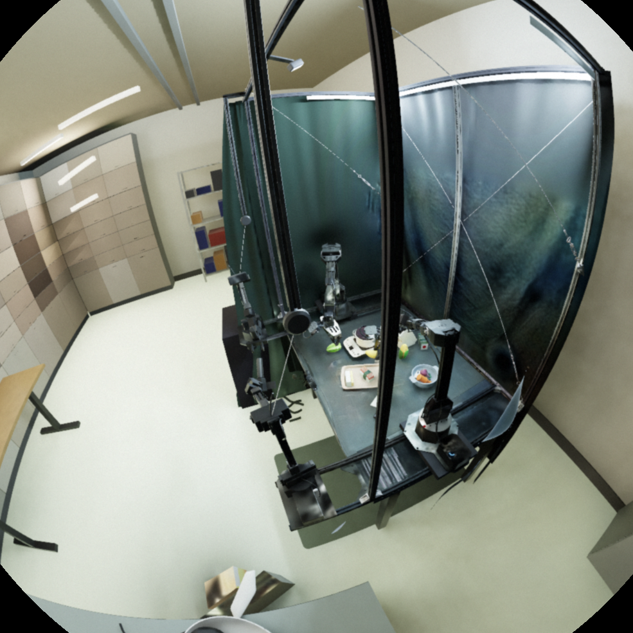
1. How far does the surface at (560, 315) lie from the point of view of this shot? [centimeters] Digits only.
68.0
2. Looking at this photo, what's the depth of the surface at (250, 117)? [centimeters] Digits only.
108.9
3. is the camera less than 70 cm away from the surface at (592, 431)
Write 1 for yes and 0 for no.
0
